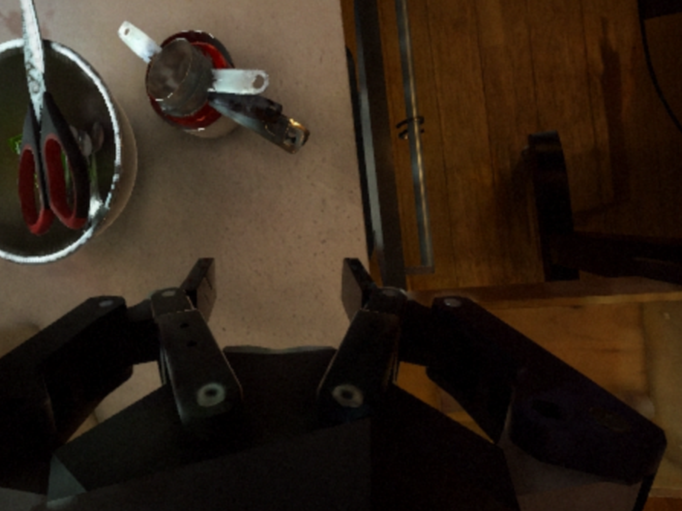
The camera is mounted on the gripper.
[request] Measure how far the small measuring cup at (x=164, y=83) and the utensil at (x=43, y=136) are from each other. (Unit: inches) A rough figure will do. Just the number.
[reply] 4
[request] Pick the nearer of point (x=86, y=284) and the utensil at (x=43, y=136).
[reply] utensil at (x=43, y=136)
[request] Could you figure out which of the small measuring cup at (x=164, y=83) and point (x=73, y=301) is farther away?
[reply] point (x=73, y=301)
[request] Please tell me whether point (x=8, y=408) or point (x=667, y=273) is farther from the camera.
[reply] point (x=667, y=273)
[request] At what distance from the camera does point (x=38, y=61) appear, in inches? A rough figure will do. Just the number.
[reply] 9
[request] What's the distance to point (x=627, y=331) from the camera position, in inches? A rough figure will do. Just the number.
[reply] 25
